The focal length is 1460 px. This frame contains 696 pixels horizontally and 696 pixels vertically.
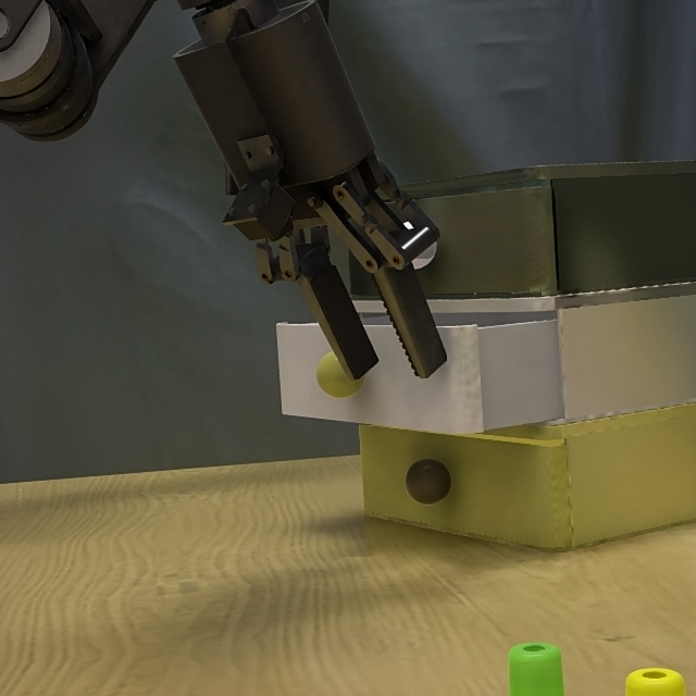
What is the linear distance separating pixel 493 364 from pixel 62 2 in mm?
405

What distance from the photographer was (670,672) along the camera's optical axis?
1.525 ft

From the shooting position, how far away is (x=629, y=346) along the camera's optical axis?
2.784 ft

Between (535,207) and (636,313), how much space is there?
0.096 meters

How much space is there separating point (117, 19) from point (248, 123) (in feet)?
1.143

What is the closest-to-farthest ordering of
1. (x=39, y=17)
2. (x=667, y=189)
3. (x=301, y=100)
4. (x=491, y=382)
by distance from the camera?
(x=301, y=100)
(x=491, y=382)
(x=667, y=189)
(x=39, y=17)

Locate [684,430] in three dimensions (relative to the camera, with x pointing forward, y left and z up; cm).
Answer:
(87.7, -20.2, -4.9)

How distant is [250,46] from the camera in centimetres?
71.0

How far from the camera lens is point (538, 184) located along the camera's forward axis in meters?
0.900

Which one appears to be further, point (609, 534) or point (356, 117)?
point (609, 534)

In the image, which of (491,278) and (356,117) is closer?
(356,117)

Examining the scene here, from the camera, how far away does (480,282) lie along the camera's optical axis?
0.852 metres

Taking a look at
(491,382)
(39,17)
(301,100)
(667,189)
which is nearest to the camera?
(301,100)

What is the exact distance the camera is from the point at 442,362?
2.578 feet

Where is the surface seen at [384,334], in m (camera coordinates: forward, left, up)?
(0.836, -0.021, 0.008)

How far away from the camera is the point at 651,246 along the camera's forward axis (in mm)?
857

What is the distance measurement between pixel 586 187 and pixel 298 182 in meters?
0.180

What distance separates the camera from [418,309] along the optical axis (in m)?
0.771

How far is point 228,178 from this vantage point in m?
1.165

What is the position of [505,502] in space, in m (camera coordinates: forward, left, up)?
(0.854, -0.092, -0.090)

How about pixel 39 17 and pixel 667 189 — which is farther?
pixel 39 17

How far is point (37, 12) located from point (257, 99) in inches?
10.36

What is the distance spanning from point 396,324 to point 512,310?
9.3cm
